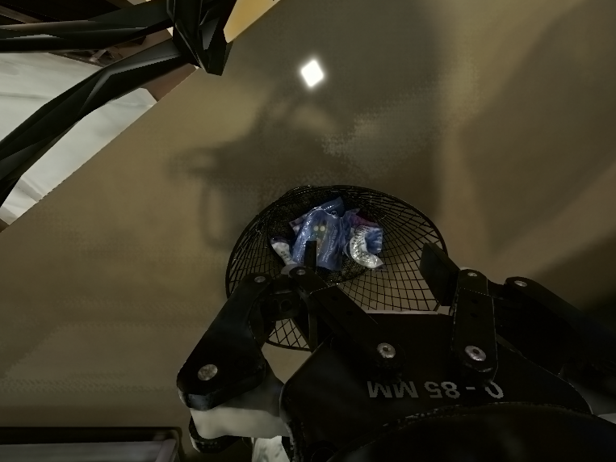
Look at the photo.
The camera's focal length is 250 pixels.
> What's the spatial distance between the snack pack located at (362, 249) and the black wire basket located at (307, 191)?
10.1 cm
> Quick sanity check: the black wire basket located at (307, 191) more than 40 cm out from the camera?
no
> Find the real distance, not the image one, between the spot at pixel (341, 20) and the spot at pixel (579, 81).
26.7 cm
